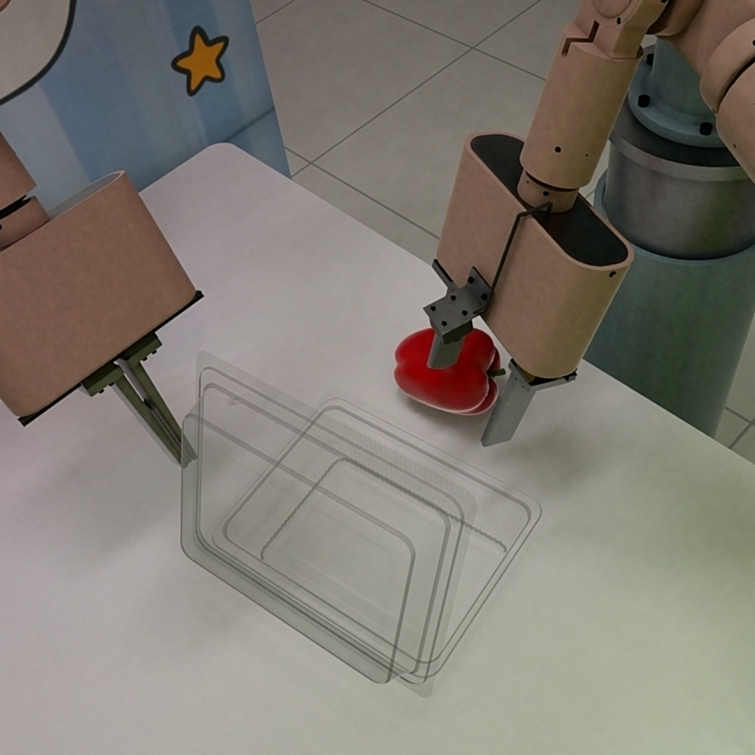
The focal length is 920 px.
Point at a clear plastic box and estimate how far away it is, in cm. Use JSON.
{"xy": [419, 557], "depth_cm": 54.5}
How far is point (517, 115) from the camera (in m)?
2.29
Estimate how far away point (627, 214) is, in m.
0.84
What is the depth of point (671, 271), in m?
0.84
